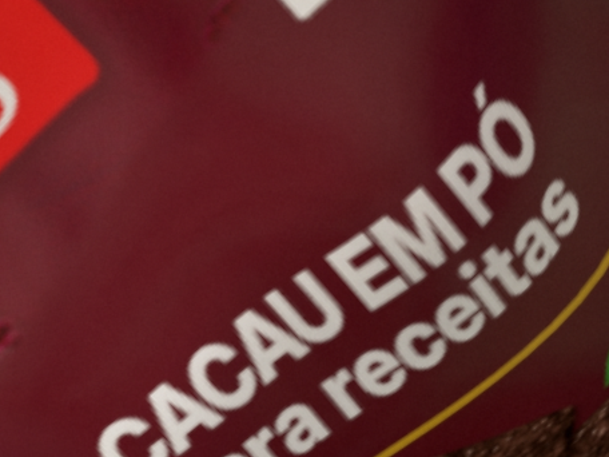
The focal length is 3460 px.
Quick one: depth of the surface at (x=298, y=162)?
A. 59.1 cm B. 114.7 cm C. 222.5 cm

A

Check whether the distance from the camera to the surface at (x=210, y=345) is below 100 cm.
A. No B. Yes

B

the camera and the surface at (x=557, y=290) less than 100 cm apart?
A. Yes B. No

A

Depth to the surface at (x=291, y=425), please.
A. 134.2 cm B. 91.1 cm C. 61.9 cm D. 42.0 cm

C

